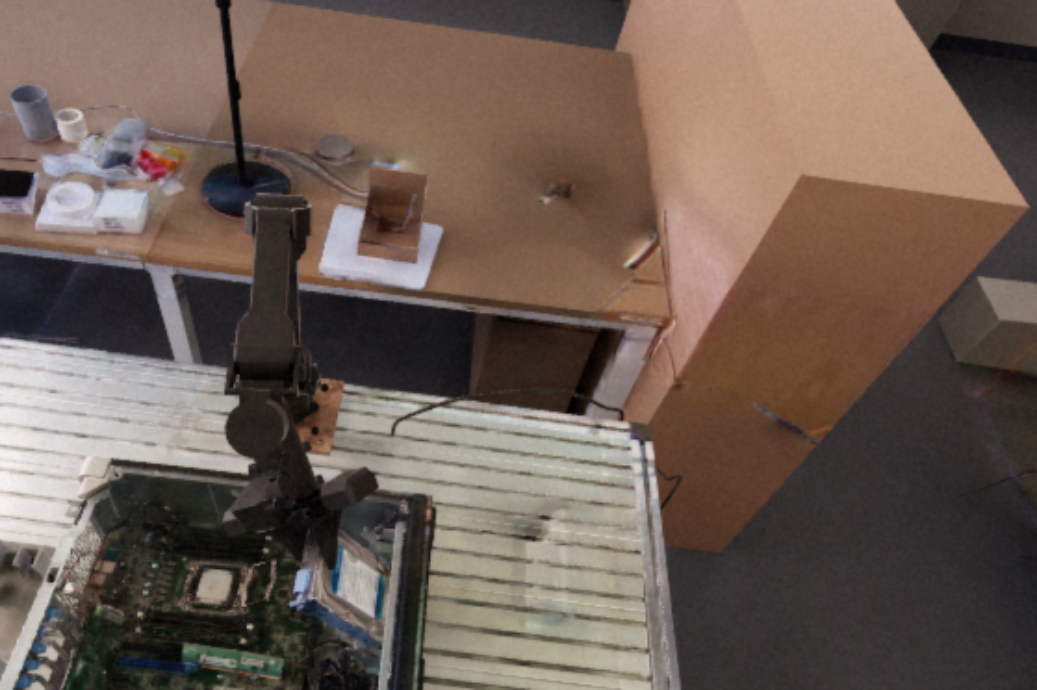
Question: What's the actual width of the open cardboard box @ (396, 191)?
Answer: The open cardboard box @ (396, 191): about 0.13m.

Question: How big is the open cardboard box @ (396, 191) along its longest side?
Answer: I'd guess 0.19m.

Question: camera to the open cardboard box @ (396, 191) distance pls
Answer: Approximately 1.60m.

